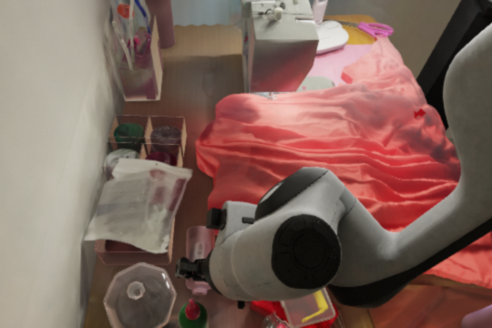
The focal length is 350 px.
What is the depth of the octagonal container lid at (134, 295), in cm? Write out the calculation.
Actual span ≈ 11.7 cm
Edges: (105, 295), (175, 295)
Span in the image = 175 - 105 = 70 px
Distance from the camera = focal length * actual span / span in the image = 350 * 11.7 / 70 = 58.5 cm
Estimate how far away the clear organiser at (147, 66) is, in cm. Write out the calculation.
Actual span ≈ 23.5 cm
Edges: (128, 5), (143, 101)
Span in the image = sqrt((143 - 128)^2 + (101 - 5)^2) = 97 px
Distance from the camera = focal length * actual span / span in the image = 350 * 23.5 / 97 = 84.8 cm
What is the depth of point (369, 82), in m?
0.912
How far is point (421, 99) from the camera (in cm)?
89.7
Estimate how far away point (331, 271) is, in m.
0.329
